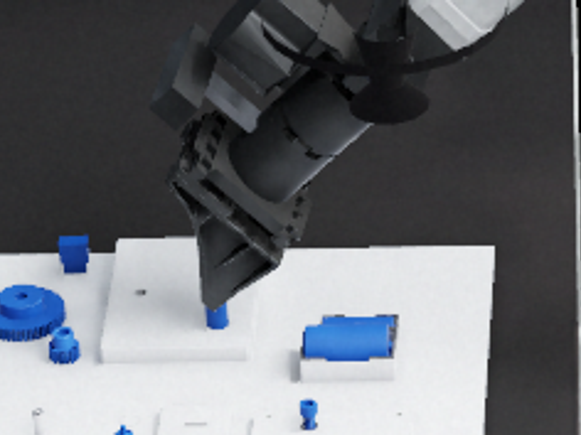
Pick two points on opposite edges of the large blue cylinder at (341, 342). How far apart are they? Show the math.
Physical span ~ 6.0 cm
Endpoints: (305, 342), (391, 342)
Span in pixels = 391 - 305 = 86 px
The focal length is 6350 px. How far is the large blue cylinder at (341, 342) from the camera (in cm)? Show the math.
Distance = focal length * physical span / span in pixels = 6350 * 6.0 / 86 = 443.0 cm
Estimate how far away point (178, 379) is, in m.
4.47
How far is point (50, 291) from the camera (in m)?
4.56
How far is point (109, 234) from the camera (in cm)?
465.2
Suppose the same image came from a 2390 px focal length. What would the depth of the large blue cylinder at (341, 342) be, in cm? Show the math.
Distance = focal length * physical span / span in pixels = 2390 * 6.0 / 86 = 166.7 cm
